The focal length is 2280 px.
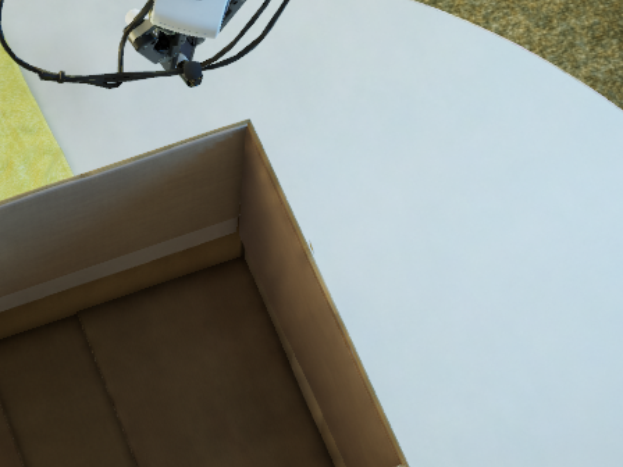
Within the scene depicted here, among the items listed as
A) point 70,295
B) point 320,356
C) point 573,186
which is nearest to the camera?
point 320,356

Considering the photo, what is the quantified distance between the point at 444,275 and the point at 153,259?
0.992 feet

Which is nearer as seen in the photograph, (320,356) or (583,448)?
(320,356)

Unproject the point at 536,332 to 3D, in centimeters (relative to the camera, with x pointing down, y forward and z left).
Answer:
(9.7, 224.4, -22.0)

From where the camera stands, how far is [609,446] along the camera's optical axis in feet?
7.204

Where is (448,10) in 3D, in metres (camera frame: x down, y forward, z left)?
(-0.317, 3.255, -0.195)

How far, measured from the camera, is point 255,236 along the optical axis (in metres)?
2.117

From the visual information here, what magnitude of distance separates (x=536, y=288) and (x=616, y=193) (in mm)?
138

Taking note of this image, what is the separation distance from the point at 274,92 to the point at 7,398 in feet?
1.411

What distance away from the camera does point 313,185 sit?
2.302 meters

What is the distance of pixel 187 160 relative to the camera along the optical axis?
2032 mm

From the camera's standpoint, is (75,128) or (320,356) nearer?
(320,356)

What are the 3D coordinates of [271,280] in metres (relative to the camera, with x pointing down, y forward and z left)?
(0.043, 2.111, 0.037)

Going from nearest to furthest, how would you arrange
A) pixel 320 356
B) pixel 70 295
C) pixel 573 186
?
pixel 320 356, pixel 70 295, pixel 573 186

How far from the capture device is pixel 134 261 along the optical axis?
2.144 meters

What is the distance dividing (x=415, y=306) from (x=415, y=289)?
18 millimetres

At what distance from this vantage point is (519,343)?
2.238m

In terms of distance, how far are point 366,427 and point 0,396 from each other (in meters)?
0.405

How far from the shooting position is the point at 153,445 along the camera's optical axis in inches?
84.89

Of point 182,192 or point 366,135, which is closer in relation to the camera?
point 182,192

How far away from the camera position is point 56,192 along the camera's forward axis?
199.0cm

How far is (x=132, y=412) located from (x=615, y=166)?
22.03 inches

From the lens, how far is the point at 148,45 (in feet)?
7.150
